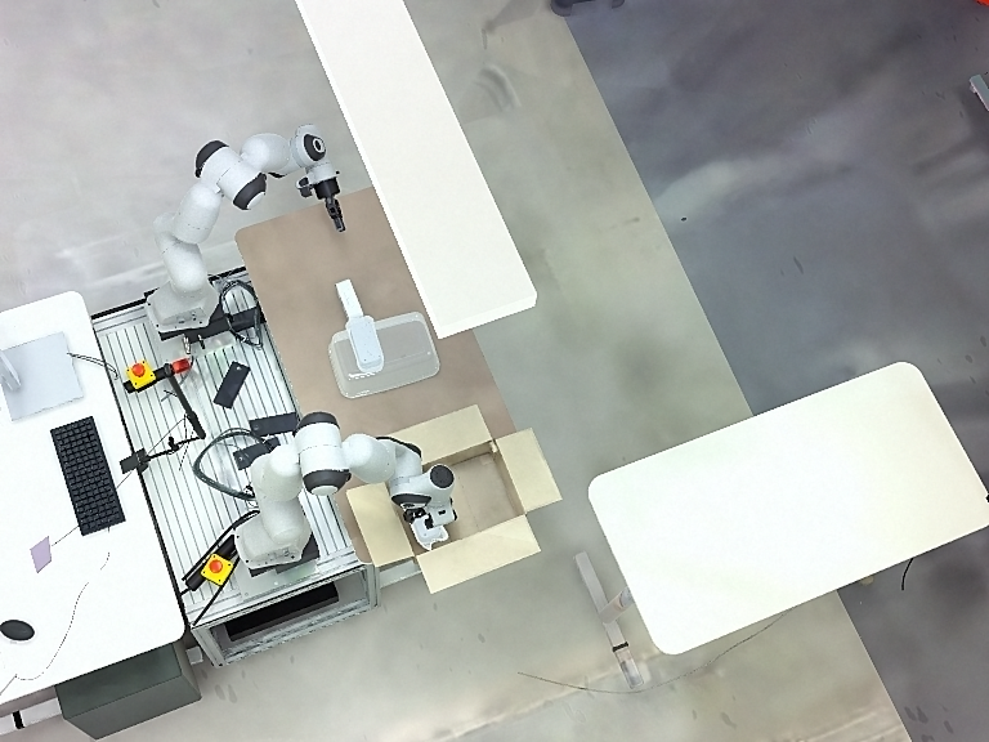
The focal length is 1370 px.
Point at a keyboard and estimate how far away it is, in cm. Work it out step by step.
Location: (86, 474)
Edge pixels: (65, 483), (109, 469)
Apparent size = sqrt((109 - 65)^2 + (483 - 469)^2) = 46 px
True size ≈ 13.4 cm
Depth = focal length * true size / apparent size = 1370 * 13.4 / 46 = 399.1 cm
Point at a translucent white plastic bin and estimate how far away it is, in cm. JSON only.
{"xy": [412, 335], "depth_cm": 423.8}
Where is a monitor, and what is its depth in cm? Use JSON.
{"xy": [39, 369], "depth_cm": 429.6}
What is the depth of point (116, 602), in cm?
404.4
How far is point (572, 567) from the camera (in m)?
5.016
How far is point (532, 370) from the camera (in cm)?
530.7
